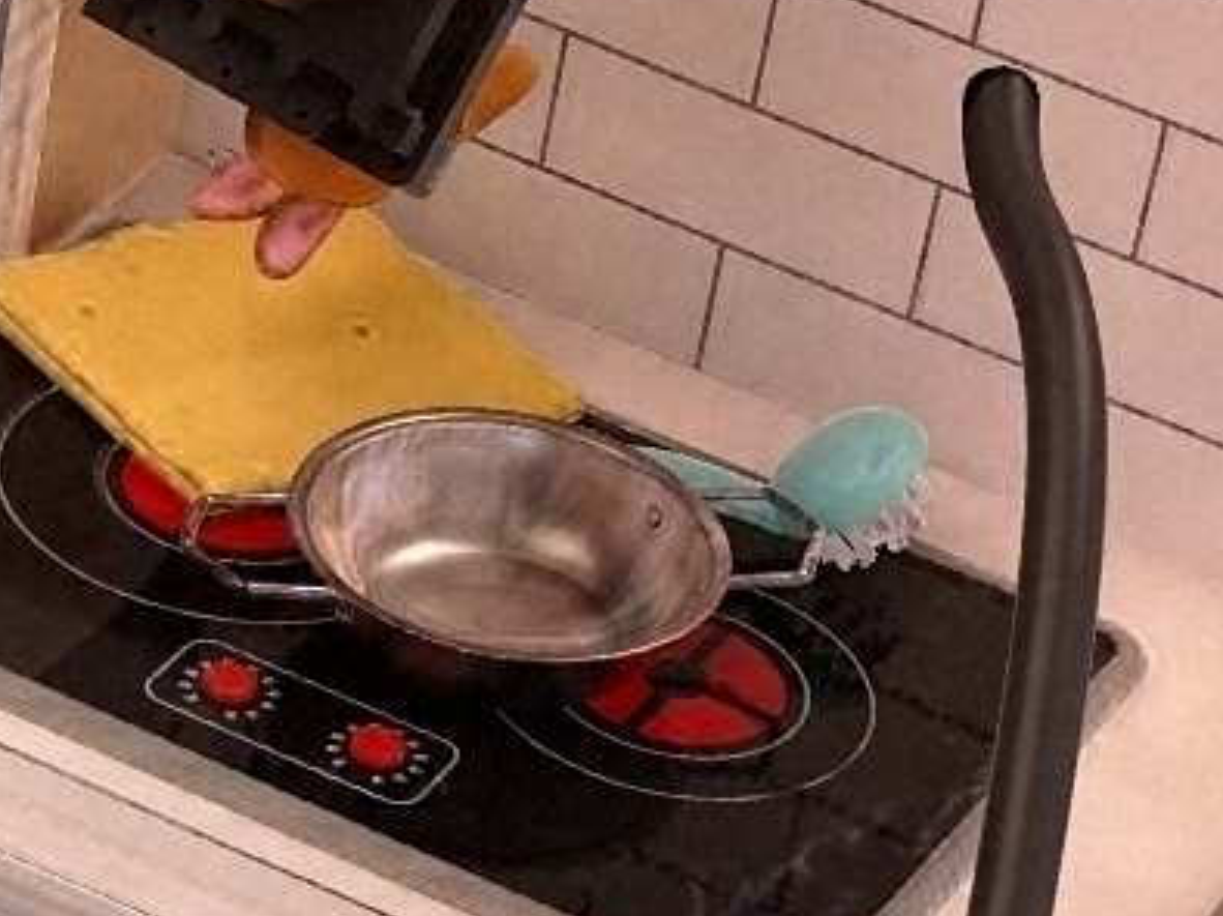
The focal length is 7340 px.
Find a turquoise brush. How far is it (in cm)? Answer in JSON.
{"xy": [852, 492], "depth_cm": 166.6}
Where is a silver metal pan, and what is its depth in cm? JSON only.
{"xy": [485, 526], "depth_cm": 166.3}
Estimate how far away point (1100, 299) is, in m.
1.71
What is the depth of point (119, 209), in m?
1.77
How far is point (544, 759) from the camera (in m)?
1.60
